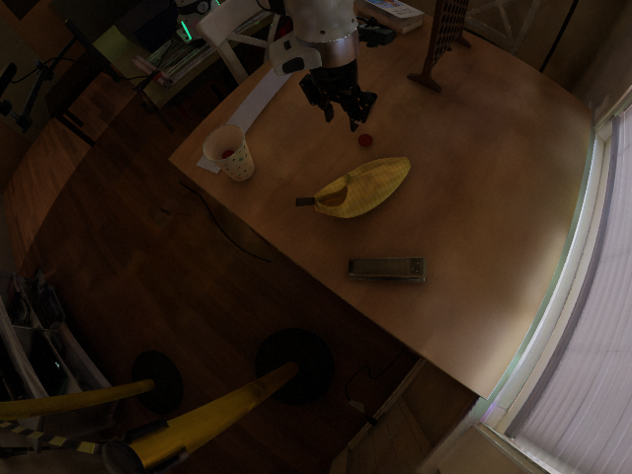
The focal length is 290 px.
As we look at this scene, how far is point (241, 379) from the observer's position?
1.181 metres

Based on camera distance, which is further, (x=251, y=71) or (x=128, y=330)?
(x=251, y=71)

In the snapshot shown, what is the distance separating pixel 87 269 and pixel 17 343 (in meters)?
0.733

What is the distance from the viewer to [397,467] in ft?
1.869

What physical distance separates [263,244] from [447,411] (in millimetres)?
1043

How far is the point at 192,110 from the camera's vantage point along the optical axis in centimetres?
171.1

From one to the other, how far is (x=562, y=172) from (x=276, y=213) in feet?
2.260

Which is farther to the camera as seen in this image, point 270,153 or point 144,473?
point 270,153

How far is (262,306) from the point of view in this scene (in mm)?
1269

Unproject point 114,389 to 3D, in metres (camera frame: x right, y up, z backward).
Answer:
(-0.857, -0.648, -0.901)

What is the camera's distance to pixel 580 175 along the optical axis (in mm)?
503

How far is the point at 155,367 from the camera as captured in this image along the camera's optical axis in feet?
3.935

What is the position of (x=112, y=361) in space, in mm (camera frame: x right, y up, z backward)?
(-1180, -723, -1279)

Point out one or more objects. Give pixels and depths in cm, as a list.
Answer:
- brown game rack (456, 14): 50.1 cm
- white chair (217, 23): 63.8 cm
- white paper cup (236, 162): 53.0 cm

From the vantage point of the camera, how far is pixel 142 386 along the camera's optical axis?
1076 mm

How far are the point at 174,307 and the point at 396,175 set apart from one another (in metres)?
1.277

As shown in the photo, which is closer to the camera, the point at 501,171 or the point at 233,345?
the point at 501,171

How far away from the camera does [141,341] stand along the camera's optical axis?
129.4 cm
